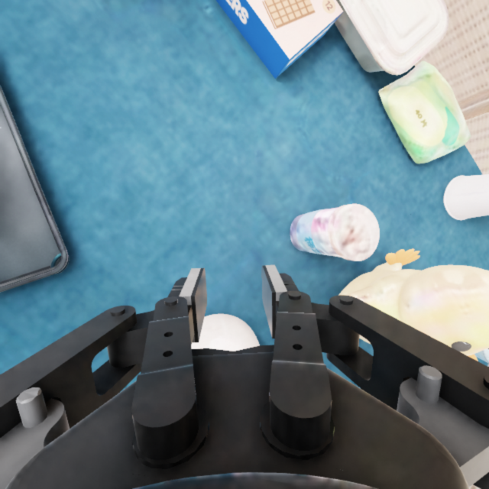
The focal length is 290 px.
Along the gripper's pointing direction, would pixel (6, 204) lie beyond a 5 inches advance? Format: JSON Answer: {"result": true}
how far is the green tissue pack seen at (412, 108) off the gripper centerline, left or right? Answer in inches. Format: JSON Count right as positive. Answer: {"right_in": 9.6}
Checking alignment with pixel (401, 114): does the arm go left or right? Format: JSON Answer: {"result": "right"}
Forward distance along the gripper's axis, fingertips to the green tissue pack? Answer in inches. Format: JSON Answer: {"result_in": 10.8}
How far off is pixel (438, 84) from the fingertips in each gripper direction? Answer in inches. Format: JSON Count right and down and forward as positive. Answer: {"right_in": 11.3, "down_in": -6.7, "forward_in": 11.6}
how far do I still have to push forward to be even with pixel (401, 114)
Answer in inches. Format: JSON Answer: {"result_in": 10.9}
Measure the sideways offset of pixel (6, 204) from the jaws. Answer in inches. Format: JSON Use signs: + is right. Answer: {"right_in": -9.1}
